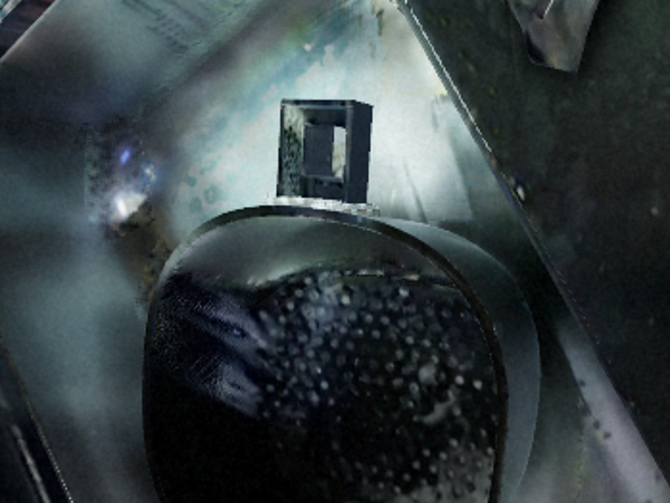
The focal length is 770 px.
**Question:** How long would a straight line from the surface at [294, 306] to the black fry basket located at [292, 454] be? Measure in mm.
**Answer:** 101 mm

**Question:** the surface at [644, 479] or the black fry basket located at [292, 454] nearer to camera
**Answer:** the surface at [644, 479]

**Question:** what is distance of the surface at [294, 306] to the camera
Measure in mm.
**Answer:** 514 mm

